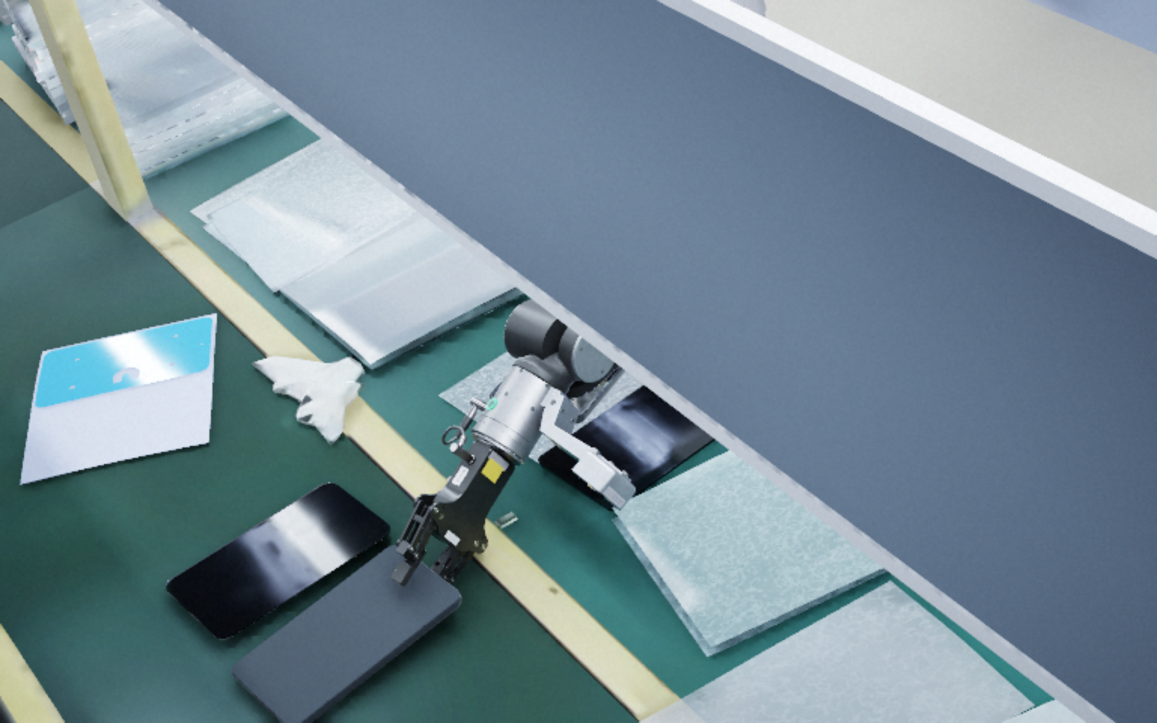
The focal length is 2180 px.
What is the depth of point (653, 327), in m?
1.320
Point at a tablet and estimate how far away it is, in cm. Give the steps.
Pixel: (356, 651)
Edges: (260, 703), (430, 569)
Span in the image = sqrt((430 - 260)^2 + (703 - 569)^2) = 216 px
True span: about 19.6 cm
Distance from the camera = focal length * true span / span in the image = 2180 * 19.6 / 216 = 197.8 cm
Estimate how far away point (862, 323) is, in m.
1.110
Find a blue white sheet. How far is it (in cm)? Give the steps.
Pixel: (71, 439)
Edges: (30, 418), (212, 377)
Span in the image = sqrt((212 - 30)^2 + (418 - 377)^2) = 187 px
True span: about 20.7 cm
Distance from the camera = focal length * true span / span in the image = 2180 * 20.7 / 187 = 241.3 cm
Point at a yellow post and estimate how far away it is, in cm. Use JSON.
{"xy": [103, 152], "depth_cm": 264.8}
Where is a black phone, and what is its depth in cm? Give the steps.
Pixel: (235, 588)
Edges: (191, 613), (364, 505)
Span in the image = sqrt((364 - 191)^2 + (613 - 505)^2) = 204 px
True span: about 19.8 cm
Distance from the camera = focal length * true span / span in the image = 2180 * 19.8 / 204 = 211.6 cm
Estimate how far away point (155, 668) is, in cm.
201.9
